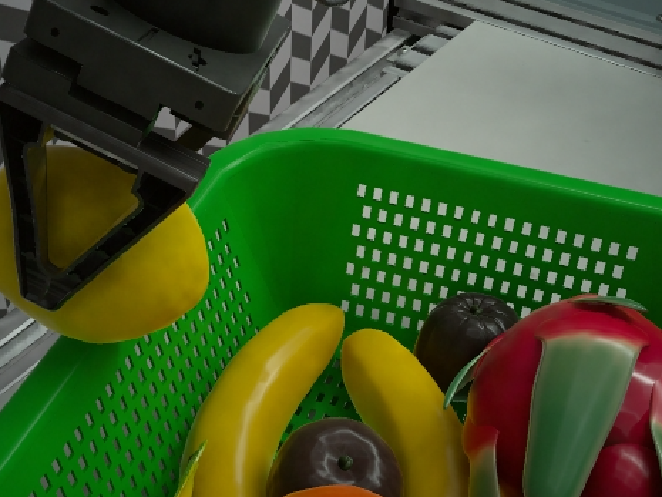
- What's the camera's distance to the red fake dragon fruit located at 602,420?
- 38.6 centimeters
- How far are point 98,135 and the red fake dragon fruit located at 602,420 from each other?
- 20.0 centimeters
- how far between point 184,389 and point 69,201
- 13.3 centimeters
- is point 98,135 more distant from the lens than point 498,130
(yes/no)
- no
